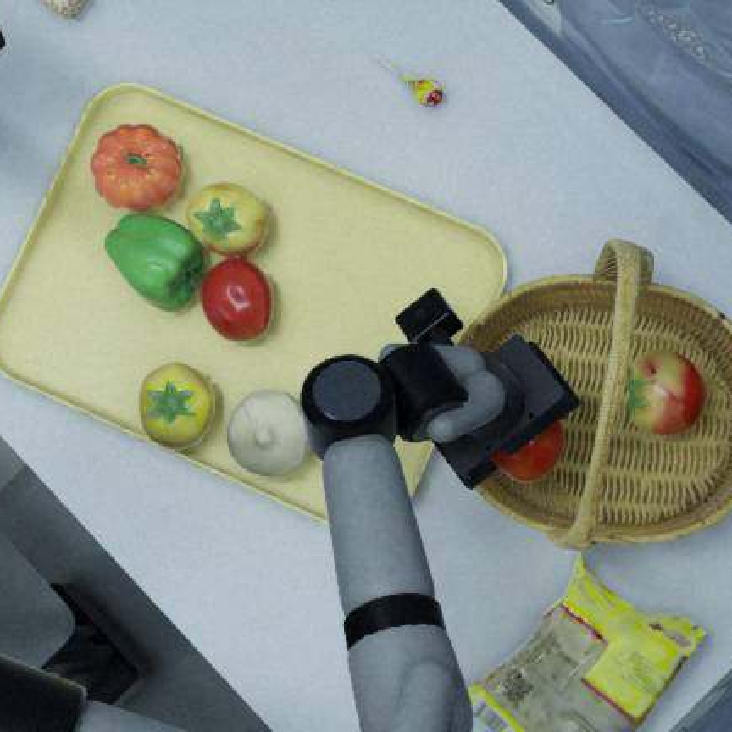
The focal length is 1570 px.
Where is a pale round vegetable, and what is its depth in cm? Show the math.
Pixel: (280, 448)
Edge pixels: (268, 389), (268, 476)
Size in pixels = 476 - 389 = 87 px
Physical size ≈ 7.6 cm
Depth = focal length × physical size / size in pixels = 1570 × 7.6 / 87 = 137.1 cm
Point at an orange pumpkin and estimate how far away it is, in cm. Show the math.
Pixel: (119, 175)
Edge pixels: (89, 167), (183, 167)
Size in pixels = 183 - 89 = 94 px
Physical size ≈ 8.4 cm
Depth = focal length × physical size / size in pixels = 1570 × 8.4 / 94 = 140.3 cm
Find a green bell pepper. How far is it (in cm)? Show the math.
Pixel: (165, 280)
Edge pixels: (120, 219), (193, 292)
Size in pixels = √((193 - 120)² + (292 - 219)²) = 103 px
Physical size ≈ 9.3 cm
Depth = focal length × physical size / size in pixels = 1570 × 9.3 / 103 = 141.8 cm
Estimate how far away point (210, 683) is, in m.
1.947
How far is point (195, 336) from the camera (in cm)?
144.4
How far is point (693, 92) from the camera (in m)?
1.347
